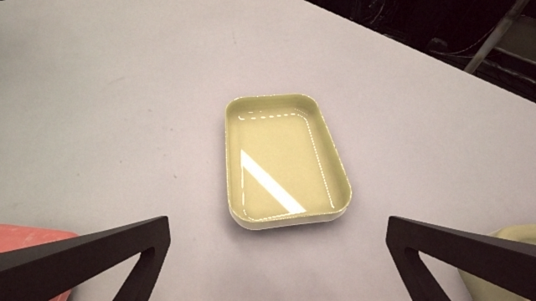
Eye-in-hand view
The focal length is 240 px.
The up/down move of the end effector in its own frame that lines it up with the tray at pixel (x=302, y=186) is 1.1 cm down.
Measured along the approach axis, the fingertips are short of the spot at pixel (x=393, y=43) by 26.2 cm.
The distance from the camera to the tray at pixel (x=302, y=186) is 18.2 cm.
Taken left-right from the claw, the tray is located 2.2 cm to the right.
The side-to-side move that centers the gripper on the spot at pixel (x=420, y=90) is 16.6 cm to the right.
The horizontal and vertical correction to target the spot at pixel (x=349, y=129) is 7.3 cm to the right and 2.5 cm up.
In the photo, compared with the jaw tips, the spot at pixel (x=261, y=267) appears lower.
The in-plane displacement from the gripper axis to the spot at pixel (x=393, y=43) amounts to 17.0 cm to the right and 12.2 cm up.
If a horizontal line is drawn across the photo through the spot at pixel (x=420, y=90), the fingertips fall below it.
